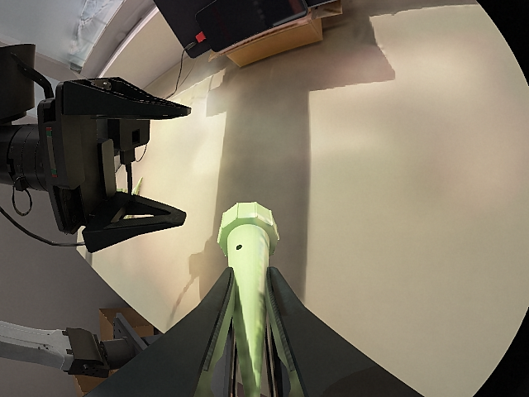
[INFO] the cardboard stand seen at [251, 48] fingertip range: 32.4 cm
